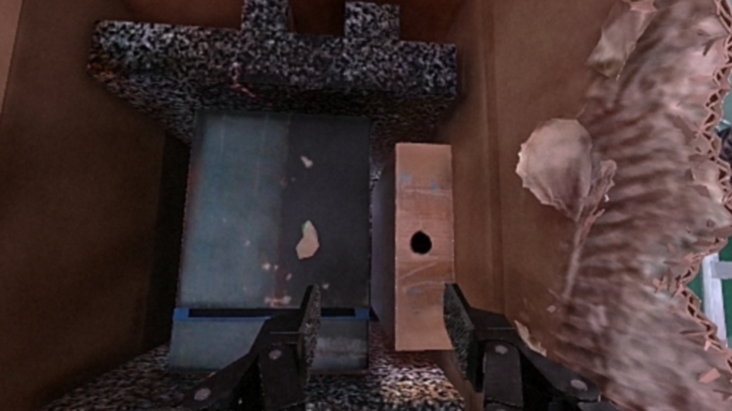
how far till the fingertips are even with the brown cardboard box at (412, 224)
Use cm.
14.2 cm.
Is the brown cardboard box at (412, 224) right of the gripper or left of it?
Right.
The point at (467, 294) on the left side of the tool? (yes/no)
No.
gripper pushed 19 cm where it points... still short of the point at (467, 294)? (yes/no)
No.
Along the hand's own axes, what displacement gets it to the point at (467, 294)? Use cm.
7.1 cm right / 5.0 cm down / 9.4 cm forward.
